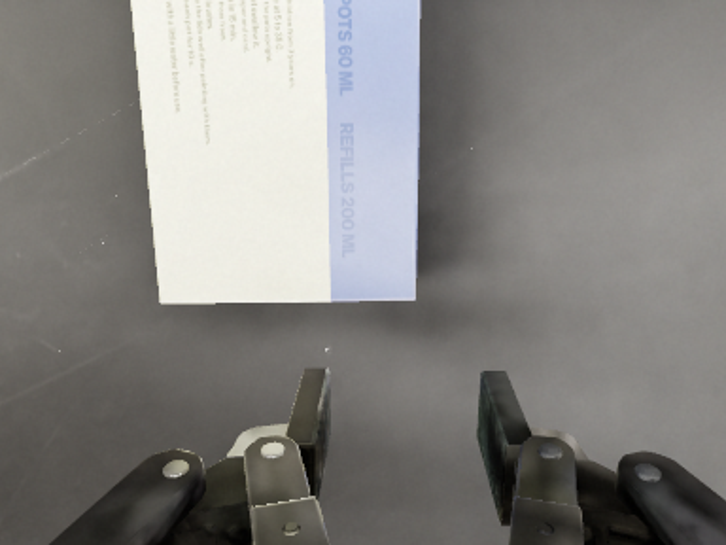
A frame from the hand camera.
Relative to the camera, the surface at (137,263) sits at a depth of 217 mm.
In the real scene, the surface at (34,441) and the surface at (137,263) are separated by 81 mm, point to point.
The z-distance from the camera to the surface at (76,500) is 240 mm.
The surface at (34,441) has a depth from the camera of 235 mm.
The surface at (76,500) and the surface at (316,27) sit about 196 mm from each other.
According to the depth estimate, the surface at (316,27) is 156 mm from the camera.
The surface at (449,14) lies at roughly 195 mm from the camera.
